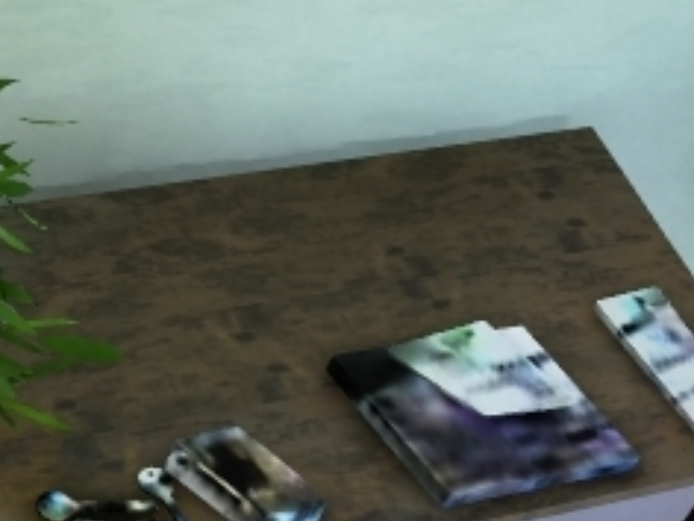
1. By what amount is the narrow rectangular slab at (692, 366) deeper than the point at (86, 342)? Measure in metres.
0.63 meters.
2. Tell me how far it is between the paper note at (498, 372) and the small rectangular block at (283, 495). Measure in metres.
0.25 meters.
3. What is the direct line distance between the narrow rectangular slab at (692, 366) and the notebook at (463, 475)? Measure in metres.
0.28 meters.
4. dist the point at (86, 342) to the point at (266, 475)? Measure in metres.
0.38 meters.
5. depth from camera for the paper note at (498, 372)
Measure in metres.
2.36 meters.
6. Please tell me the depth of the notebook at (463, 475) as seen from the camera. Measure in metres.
2.27 meters.
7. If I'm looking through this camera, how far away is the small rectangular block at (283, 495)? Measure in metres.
2.18 meters.
